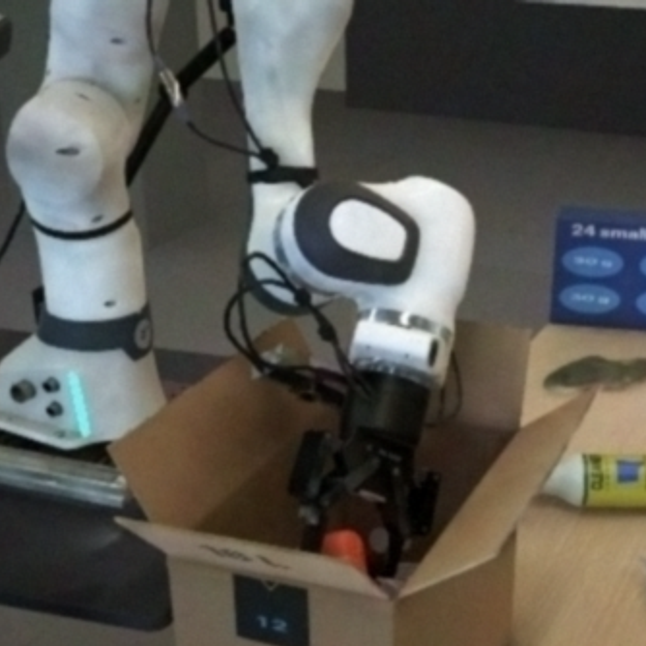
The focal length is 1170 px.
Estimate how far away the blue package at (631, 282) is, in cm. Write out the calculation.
Physical size ≈ 21.5 cm
Edge pixels: (628, 330), (636, 210)
Size in pixels = √((636 − 628)² + (330 − 210)²) = 120 px
Depth = focal length × physical size / size in pixels = 1170 × 21.5 / 120 = 209.6 cm
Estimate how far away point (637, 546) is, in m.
1.481
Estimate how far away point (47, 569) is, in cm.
119.4
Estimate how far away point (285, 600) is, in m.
0.954
